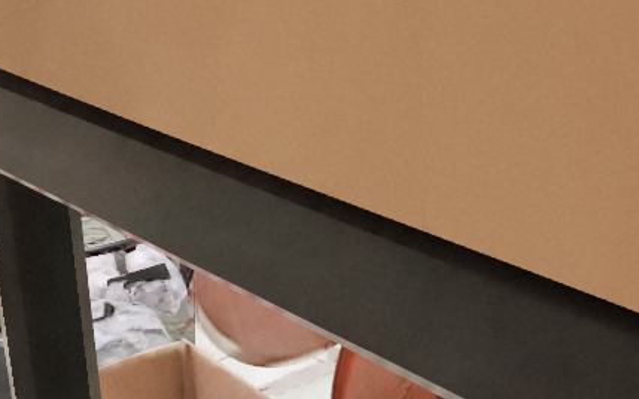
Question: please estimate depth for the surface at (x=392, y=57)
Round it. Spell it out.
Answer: thirteen centimetres

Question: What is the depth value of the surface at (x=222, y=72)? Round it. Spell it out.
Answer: fifteen centimetres

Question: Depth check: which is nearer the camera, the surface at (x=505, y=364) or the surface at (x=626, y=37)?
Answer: the surface at (x=626, y=37)

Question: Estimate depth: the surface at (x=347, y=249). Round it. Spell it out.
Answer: fifteen centimetres

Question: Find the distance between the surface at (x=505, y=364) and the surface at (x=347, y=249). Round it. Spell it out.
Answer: three centimetres

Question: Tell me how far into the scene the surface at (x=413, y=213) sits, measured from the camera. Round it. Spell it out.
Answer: thirteen centimetres

